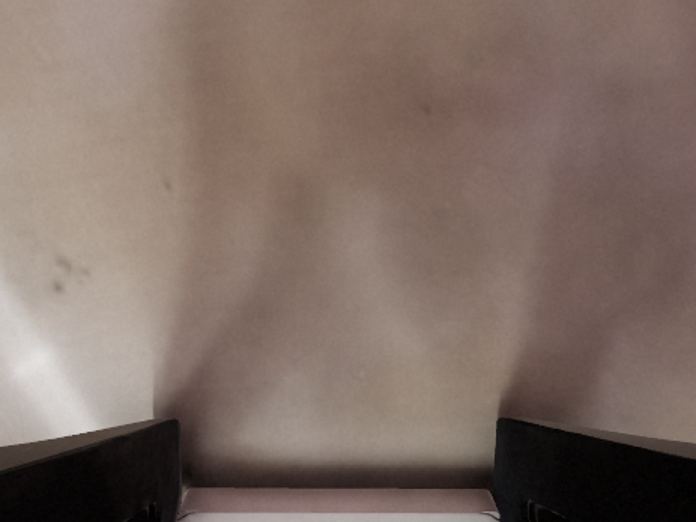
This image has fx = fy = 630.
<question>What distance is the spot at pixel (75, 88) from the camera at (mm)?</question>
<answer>Approx. 88 mm.</answer>
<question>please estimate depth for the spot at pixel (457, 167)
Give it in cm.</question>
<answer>Approx. 9.3 cm.</answer>
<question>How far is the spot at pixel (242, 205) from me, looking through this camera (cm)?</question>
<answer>Approx. 9.3 cm.</answer>
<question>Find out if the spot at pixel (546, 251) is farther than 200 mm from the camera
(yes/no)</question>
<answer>No.</answer>
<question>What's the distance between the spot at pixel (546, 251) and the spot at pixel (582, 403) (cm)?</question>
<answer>Approx. 2.6 cm.</answer>
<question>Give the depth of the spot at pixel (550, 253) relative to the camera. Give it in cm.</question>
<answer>Approx. 9.7 cm.</answer>
